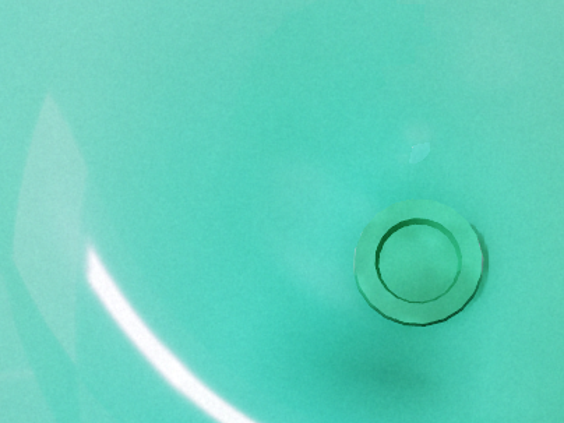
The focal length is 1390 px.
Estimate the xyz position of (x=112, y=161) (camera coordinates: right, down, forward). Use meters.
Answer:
(-0.009, -0.003, 0.073)

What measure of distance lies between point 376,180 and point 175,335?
0.013 metres

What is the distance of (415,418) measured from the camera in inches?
2.66

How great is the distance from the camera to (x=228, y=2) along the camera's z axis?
75 millimetres

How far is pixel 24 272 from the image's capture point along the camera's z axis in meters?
0.073

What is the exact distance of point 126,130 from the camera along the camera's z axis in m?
0.073

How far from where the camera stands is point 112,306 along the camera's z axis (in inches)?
2.79

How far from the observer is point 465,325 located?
0.226 ft

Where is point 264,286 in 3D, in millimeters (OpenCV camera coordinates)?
(-1, 4, 70)

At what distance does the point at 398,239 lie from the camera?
7.0cm

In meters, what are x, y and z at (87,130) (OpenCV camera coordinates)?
(-0.010, -0.004, 0.074)

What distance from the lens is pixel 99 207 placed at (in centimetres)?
7.2

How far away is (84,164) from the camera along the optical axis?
0.240ft
